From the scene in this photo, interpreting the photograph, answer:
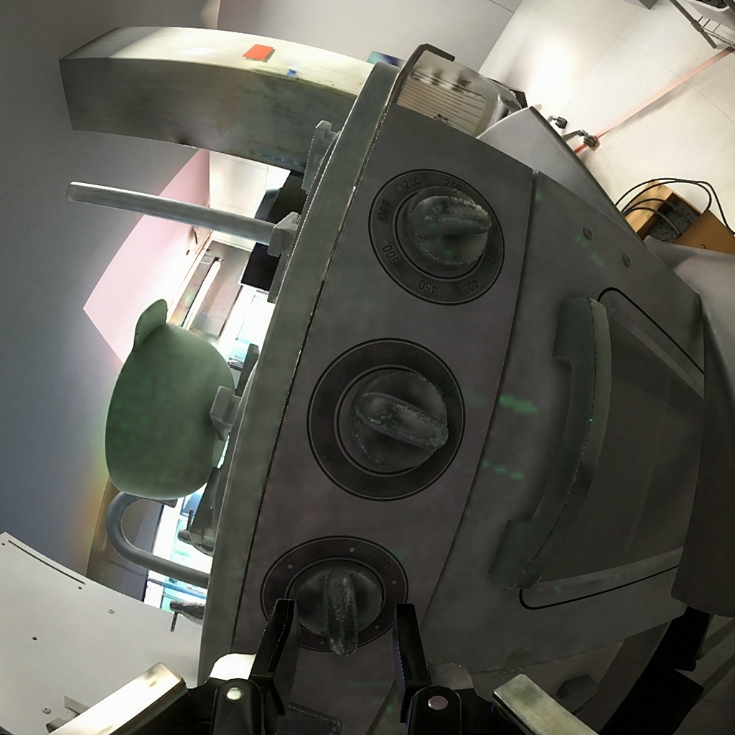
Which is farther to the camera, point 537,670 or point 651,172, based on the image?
point 651,172

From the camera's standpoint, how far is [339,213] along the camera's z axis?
0.118 m

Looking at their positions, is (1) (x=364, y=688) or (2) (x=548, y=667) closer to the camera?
(1) (x=364, y=688)

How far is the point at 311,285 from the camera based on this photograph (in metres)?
0.116

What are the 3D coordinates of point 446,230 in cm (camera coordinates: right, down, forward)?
(2.8, -4.8, 11.6)

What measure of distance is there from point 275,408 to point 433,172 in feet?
0.368

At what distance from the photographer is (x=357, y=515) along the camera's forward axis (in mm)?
122

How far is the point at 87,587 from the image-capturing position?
0.318 meters

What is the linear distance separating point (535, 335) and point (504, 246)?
0.130ft

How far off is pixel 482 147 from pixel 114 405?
22.2 cm

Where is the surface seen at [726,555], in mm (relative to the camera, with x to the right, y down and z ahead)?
(189, 99, 101)

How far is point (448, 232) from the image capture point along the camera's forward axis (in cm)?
11.9

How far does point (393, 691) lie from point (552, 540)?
4.38 inches

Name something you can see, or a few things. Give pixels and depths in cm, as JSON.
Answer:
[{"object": "oven knob", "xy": [321, 601], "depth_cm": 10.8}, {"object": "green bowl", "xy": [181, 392], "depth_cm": 17.3}, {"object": "tap spout", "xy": [164, 567], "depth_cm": 29.8}, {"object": "tap knob", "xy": [181, 608], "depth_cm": 29.9}]

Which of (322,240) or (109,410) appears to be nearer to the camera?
(322,240)

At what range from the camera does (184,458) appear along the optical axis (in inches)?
6.84

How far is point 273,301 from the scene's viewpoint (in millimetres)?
256

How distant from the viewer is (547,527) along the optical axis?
0.370 feet
